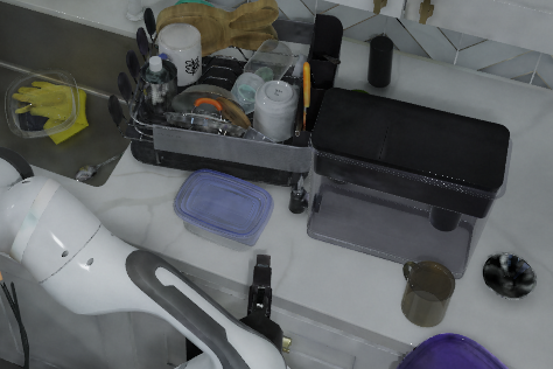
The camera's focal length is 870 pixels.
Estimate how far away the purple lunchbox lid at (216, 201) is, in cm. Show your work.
Physical size ≈ 16.4 cm
Edge pixels: (179, 187), (268, 222)
Size in the image = √((268 − 179)² + (222 − 187)²) = 96 px
Depth = focal length × physical size ÷ size in the image = 870 × 16.4 ÷ 96 = 148.6 cm
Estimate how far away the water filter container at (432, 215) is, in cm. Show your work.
Physical size ≈ 27.2 cm
Edge pixels: (311, 162), (492, 210)
Size in the image = √((492 − 311)² + (210 − 162)²) = 187 px
Depth = focal length × physical size ÷ size in the image = 870 × 27.2 ÷ 187 = 126.5 cm
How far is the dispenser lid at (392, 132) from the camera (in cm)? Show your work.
Physical size ≈ 28.3 cm
Edge pixels: (317, 115), (506, 160)
Size in the image = √((506 − 317)² + (160 − 115)²) = 194 px
Depth = focal length × physical size ÷ size in the image = 870 × 28.3 ÷ 194 = 126.9 cm
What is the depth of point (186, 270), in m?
1.500
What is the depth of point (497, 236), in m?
1.485
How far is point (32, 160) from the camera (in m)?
1.966
